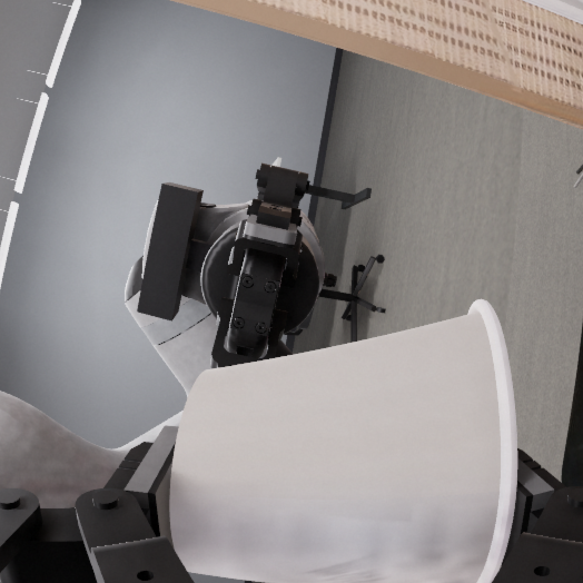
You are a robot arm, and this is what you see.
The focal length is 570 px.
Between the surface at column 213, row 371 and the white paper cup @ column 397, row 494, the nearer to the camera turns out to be the white paper cup @ column 397, row 494.
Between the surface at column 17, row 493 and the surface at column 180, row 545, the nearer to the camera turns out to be the surface at column 17, row 493.
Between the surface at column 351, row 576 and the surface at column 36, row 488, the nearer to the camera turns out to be the surface at column 351, row 576.
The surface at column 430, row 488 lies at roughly four inches from the camera.
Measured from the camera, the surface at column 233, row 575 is five inches away.
